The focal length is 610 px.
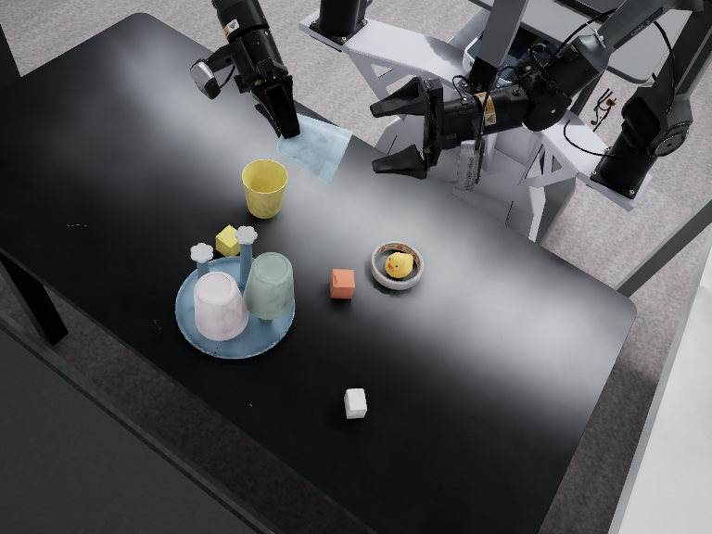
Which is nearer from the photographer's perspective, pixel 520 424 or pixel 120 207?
pixel 520 424

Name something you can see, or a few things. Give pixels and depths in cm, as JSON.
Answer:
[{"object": "blue cup", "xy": [313, 148], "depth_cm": 77.2}, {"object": "white tape roll", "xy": [405, 285], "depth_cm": 100.3}, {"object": "yellow cup", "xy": [260, 188], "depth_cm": 106.8}, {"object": "pinkish white cup", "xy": [210, 294], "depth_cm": 80.3}, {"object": "yellow toy duck", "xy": [402, 262], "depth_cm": 99.9}, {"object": "green cup", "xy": [263, 302], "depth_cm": 85.5}]

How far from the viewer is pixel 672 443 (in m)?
0.821

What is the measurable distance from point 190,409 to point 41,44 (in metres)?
1.494

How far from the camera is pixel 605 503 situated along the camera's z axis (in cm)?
152.0

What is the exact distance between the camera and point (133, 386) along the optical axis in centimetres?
151.8

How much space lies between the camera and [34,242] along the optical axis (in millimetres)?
968

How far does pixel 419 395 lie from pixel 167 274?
17.34 inches

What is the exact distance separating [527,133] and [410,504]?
2.566 ft

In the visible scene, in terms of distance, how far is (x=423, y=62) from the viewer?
127.2 centimetres

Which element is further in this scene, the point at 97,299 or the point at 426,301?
the point at 426,301

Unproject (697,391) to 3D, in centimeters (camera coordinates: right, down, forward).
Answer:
(49.1, 17.9, 87.1)

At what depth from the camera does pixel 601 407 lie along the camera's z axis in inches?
65.65

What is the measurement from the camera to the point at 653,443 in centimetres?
81.7

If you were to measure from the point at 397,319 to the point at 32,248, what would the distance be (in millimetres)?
591

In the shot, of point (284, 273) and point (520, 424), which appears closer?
point (284, 273)

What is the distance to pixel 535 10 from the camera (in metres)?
1.241

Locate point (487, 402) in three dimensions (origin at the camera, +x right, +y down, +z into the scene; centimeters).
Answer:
(20.0, 20.7, 92.4)
